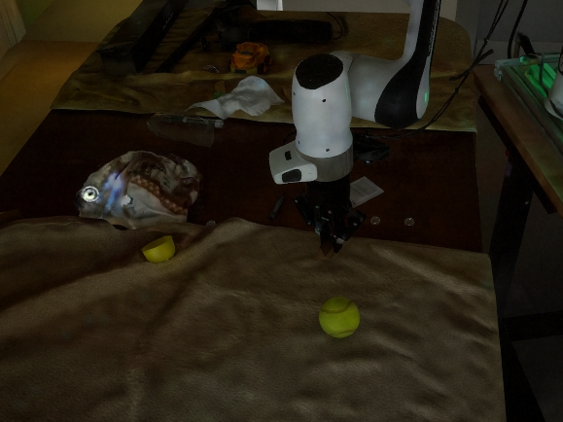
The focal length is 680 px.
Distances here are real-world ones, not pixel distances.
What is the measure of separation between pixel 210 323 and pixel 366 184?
1.485ft

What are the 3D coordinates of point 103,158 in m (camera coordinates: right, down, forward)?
(-0.391, -0.114, 1.506)

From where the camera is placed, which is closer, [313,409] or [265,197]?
[313,409]

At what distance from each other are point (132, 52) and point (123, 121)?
214 mm

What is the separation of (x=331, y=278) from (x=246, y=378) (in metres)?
0.242

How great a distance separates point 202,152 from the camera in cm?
150.0

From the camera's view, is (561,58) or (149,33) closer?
(561,58)

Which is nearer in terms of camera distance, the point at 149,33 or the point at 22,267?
the point at 22,267

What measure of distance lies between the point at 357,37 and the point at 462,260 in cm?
87.5

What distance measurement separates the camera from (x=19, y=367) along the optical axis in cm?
107.2

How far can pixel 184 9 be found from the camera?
2.063 m

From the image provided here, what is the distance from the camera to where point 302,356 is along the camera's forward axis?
105.1cm

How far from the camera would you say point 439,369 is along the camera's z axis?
101.3 centimetres

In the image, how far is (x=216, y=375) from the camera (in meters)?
1.033

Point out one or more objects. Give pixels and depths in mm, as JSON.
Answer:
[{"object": "plastic bag", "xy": [168, 123], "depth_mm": 1526}, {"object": "white tissue", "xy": [250, 90], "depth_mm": 1601}, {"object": "long black bar", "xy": [215, 10], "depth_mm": 1953}]

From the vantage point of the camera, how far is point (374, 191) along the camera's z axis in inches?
53.17

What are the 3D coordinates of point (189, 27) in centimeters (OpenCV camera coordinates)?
(-26.4, -52.5, 195.3)

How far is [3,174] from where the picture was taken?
1.487m
